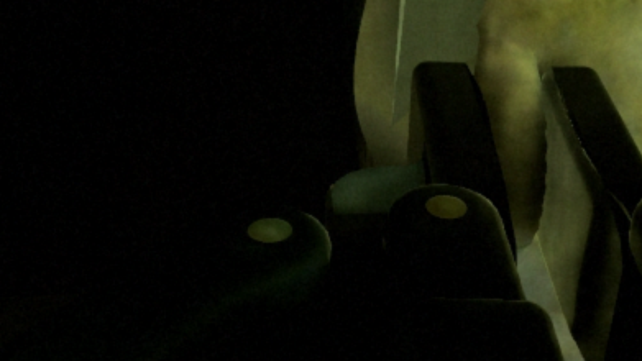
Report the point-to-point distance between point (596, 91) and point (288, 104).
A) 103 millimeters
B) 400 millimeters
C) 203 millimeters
C)
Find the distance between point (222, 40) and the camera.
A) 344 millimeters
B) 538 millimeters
A)
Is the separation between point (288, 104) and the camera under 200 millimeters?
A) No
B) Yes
A)
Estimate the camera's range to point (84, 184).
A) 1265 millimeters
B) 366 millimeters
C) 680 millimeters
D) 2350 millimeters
B)
